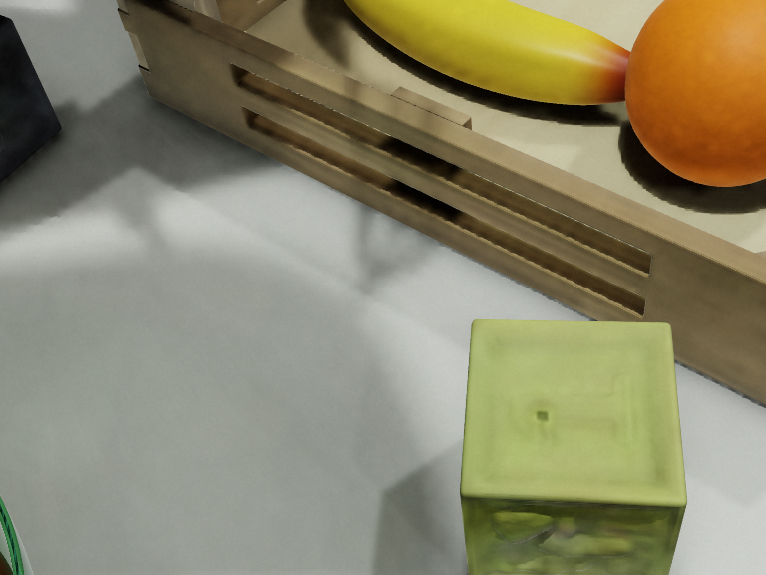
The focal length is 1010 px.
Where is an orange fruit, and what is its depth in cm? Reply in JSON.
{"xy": [755, 87], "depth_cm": 31.3}
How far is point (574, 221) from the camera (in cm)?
31.9
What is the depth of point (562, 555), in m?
0.259
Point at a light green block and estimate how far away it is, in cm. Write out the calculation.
Pixel: (534, 431)
Edge pixels: (462, 447), (681, 447)
Apparent size = 681 - 462 = 219 px
Real size ≈ 5.2 cm
Distance from the camera = focal length * real size / apparent size = 1010 * 5.2 / 219 = 24.0 cm
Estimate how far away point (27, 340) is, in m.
0.348
